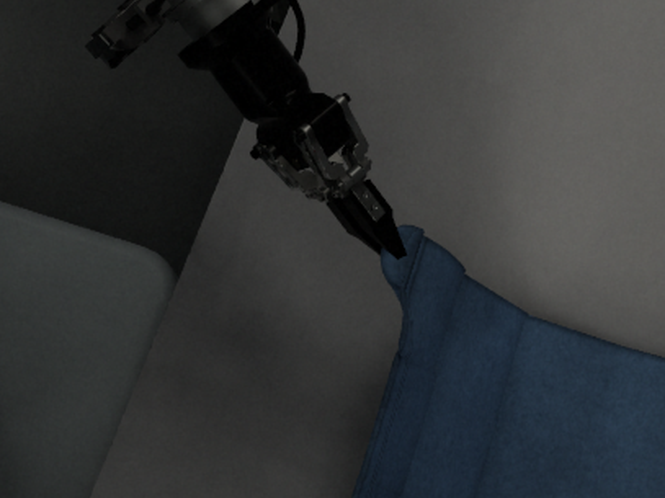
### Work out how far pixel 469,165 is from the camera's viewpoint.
Around 114.7 cm

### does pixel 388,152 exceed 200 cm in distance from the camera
No

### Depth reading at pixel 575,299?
Around 111.7 cm

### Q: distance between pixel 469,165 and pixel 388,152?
Around 6.5 cm

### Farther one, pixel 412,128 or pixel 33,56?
Pixel 33,56

